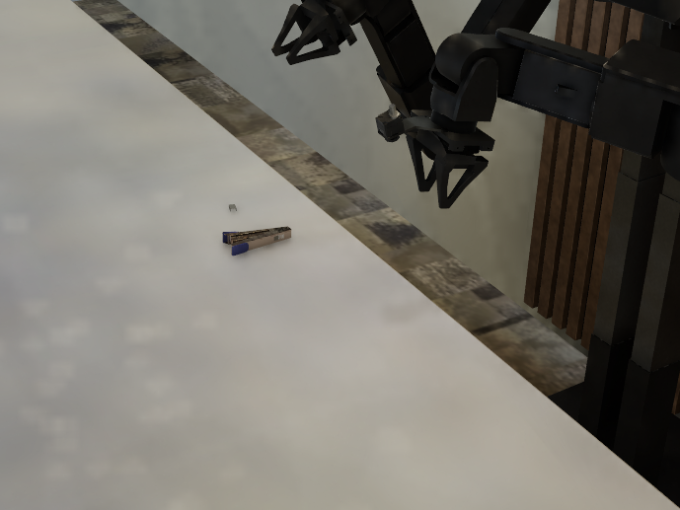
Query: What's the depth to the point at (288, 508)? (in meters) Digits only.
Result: 1.09
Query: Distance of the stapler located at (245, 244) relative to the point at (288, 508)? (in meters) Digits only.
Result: 0.49
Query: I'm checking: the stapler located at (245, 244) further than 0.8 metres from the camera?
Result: yes
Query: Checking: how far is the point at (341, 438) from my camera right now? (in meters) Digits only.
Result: 1.19
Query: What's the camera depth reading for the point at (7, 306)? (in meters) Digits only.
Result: 1.38
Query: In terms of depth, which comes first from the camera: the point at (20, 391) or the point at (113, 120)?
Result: point at (20, 391)
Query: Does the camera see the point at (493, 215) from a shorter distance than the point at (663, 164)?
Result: no
